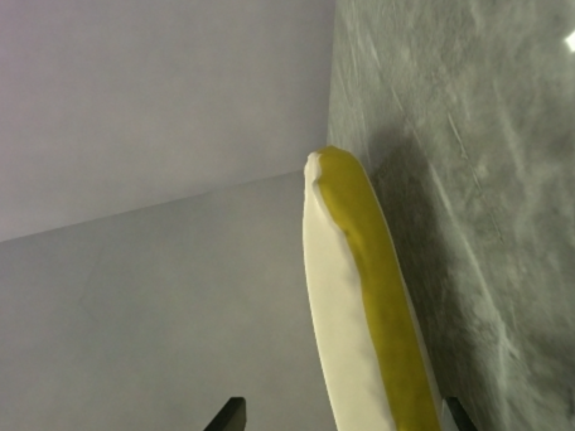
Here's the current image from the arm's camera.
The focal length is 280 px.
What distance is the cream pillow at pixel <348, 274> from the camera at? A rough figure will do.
7 inches

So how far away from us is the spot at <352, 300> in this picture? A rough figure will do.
7 inches

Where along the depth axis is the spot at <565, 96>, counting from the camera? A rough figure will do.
2 inches

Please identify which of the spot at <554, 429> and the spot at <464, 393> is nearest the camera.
the spot at <554, 429>

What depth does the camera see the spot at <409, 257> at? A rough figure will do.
9 inches

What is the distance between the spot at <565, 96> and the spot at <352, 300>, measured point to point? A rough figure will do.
6 inches

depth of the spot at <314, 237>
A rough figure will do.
9 inches

